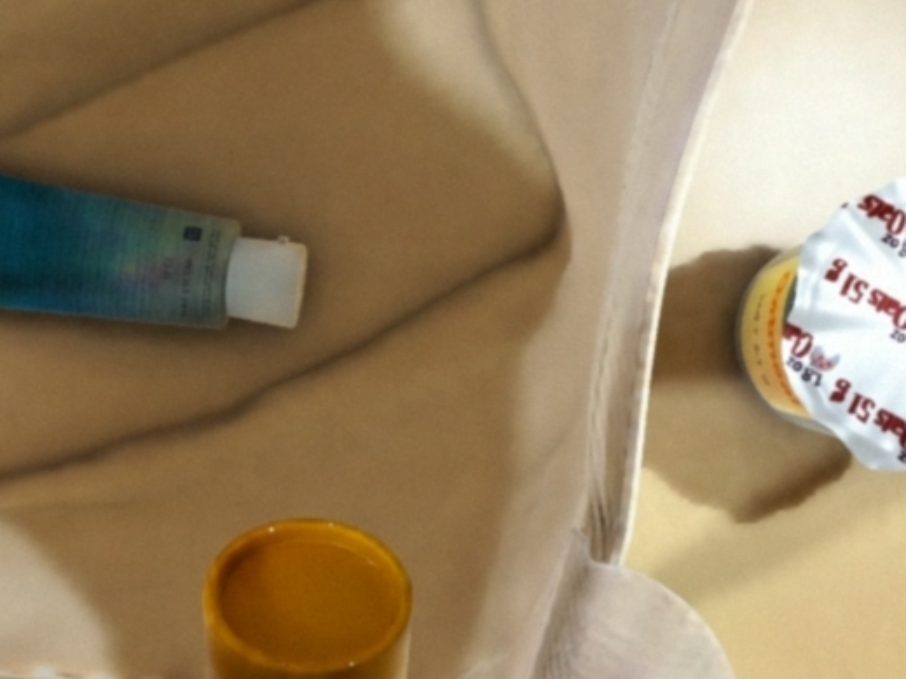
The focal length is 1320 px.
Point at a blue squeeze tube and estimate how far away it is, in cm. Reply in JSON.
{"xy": [164, 259], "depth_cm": 47.8}
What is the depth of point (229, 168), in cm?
50.5
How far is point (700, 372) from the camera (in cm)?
50.7
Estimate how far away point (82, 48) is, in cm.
49.6
